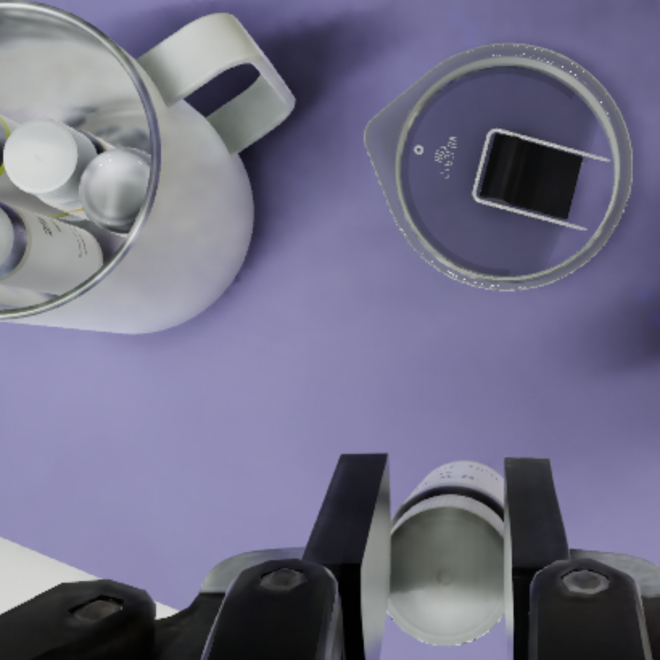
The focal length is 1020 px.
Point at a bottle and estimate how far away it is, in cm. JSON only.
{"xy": [45, 247], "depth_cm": 30.7}
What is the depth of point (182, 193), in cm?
28.2
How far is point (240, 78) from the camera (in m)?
0.365
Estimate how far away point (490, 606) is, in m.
0.153
